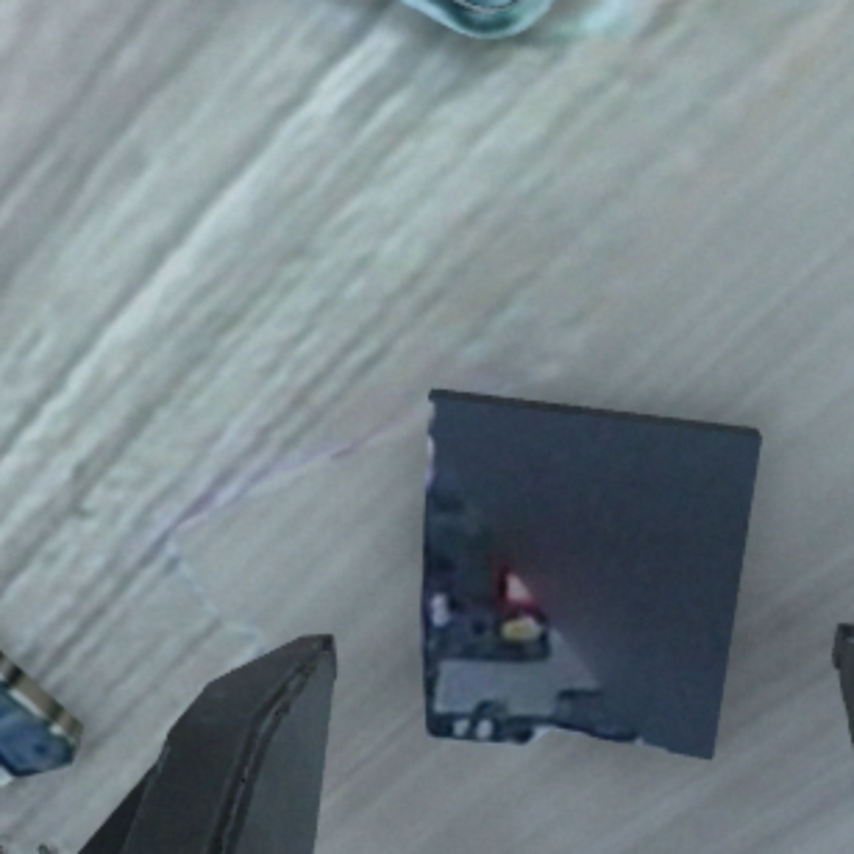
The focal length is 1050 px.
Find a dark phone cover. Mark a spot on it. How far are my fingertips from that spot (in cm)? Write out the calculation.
Where the fingertips would meet: at (586, 645), depth ≈ 12.2 cm
Dark phone cover: at (630, 605), depth ≈ 14.7 cm
Forward = object depth - fingertip depth = 14.7 - 12.2 = 2.5 cm
Right of the fingertips ≈ 0.7 cm
Down from the fingertips ≈ -0.2 cm
Straight-line distance = √(forward² + right² + down²) = √(2.5² + 0.7² + (-0.2)²) = 2.6 cm
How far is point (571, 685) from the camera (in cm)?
15.4
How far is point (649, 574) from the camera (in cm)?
14.5
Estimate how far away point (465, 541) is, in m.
0.14
